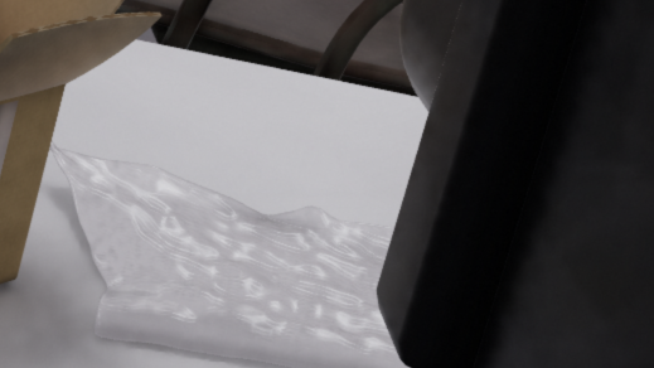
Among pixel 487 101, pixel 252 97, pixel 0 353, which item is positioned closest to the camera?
pixel 487 101

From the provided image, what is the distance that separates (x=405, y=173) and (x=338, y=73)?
1.26 meters

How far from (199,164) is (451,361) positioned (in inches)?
36.47

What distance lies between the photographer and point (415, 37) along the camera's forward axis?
1129mm

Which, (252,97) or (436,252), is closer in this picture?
(436,252)

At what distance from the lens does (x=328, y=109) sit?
2107mm

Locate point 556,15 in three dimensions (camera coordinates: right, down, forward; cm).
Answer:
(6.4, -4.7, 99.2)

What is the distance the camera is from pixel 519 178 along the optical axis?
1.01 m

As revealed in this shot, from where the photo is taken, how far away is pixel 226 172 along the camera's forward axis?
1.94 meters

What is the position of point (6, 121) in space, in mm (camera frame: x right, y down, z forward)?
(-147, -29, 1624)

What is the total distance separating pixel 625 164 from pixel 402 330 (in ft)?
0.43

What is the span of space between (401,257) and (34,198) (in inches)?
25.67

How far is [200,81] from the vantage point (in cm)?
208.9

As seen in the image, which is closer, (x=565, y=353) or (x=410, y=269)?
(x=565, y=353)

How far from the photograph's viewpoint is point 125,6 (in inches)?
134.60

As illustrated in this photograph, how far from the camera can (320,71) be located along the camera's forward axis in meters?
3.29

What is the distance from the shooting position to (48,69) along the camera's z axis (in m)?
1.60
